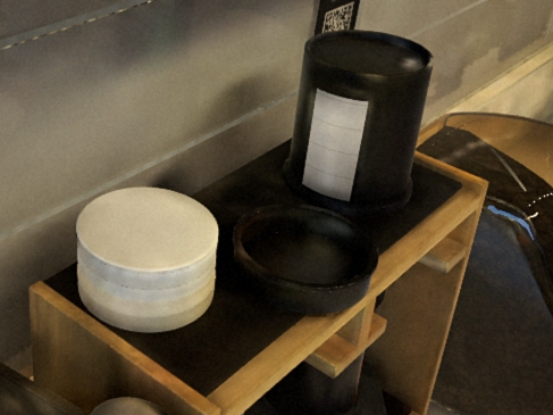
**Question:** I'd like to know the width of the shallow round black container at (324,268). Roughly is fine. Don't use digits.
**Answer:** seven centimetres

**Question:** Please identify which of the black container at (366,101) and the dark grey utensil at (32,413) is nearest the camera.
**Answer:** the dark grey utensil

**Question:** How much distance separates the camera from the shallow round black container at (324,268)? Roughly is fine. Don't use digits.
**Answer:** forty-three centimetres

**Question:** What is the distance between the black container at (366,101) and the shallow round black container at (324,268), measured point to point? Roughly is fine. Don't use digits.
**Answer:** nine centimetres

